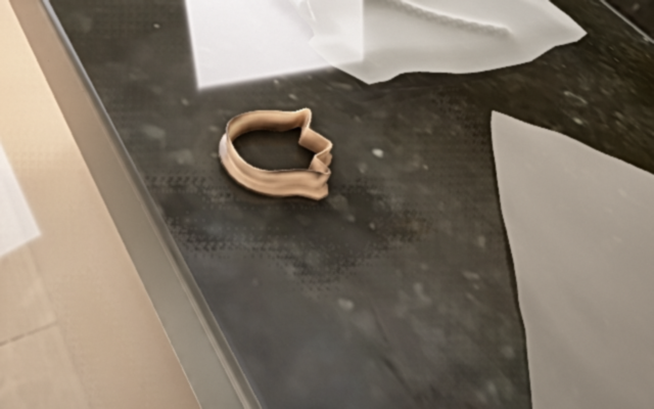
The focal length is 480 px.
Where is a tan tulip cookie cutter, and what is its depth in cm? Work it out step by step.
Pixel: (239, 172)
Endpoints: (218, 147), (332, 155)
Span in the image = √((332 - 218)² + (155 - 147)²) = 114 px
True span ≈ 5.4 cm
Depth = focal length × true span / span in the image = 480 × 5.4 / 114 = 22.7 cm
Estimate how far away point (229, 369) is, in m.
0.17
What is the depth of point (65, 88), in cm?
26.2
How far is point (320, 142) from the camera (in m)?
0.23
